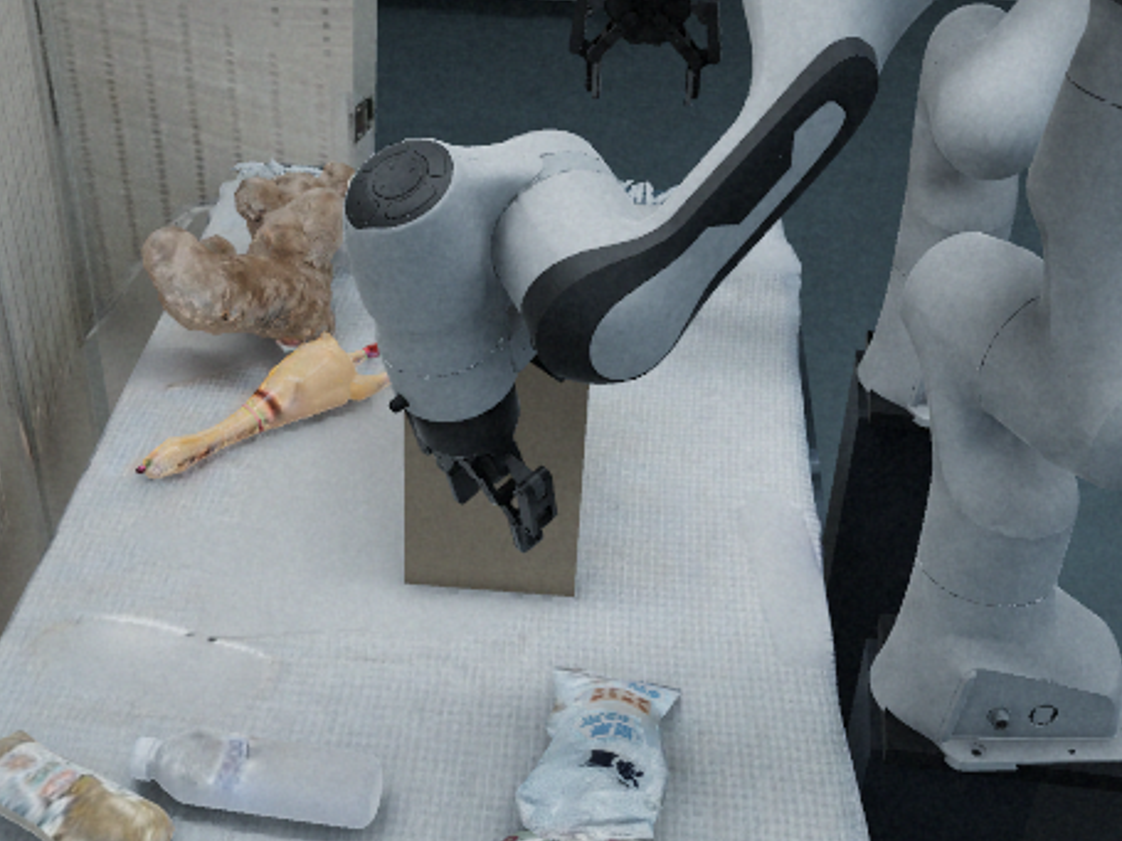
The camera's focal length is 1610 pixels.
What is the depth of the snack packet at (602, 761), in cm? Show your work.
Real size ≈ 10.0 cm
Opposite edges: (546, 749), (670, 777)
Apparent size = √((670 − 546)² + (777 − 749)²) = 127 px
Depth = focal length × real size / apparent size = 1610 × 10.0 / 127 = 126.8 cm
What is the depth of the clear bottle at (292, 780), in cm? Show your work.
Real size ≈ 18.2 cm
Opposite edges: (148, 758), (379, 794)
Apparent size = √((379 − 148)² + (794 − 758)²) = 234 px
Depth = focal length × real size / apparent size = 1610 × 18.2 / 234 = 125.2 cm
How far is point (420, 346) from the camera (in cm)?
101.2
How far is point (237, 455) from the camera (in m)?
1.62
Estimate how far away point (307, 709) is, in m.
1.33
